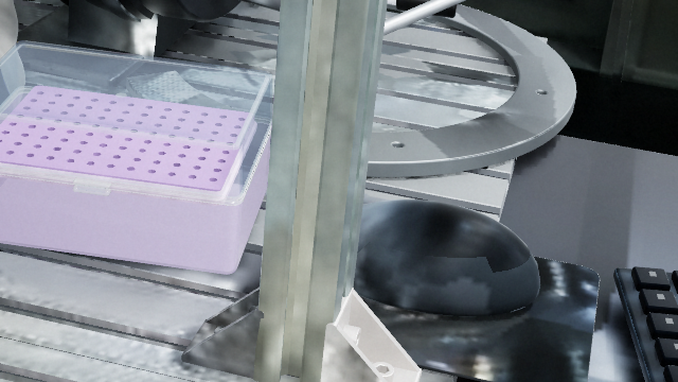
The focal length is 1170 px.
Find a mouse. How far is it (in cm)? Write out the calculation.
Location: (414, 274)
Edges: (443, 316), (456, 204)
Size in the image = √((456 - 443)² + (316 - 204)²) = 113 px
Real size ≈ 4.9 cm
Depth = focal length × real size / size in the image = 1170 × 4.9 / 113 = 50.7 cm
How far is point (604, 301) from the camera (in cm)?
55.0
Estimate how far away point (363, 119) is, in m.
0.411
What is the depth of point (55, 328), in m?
0.472
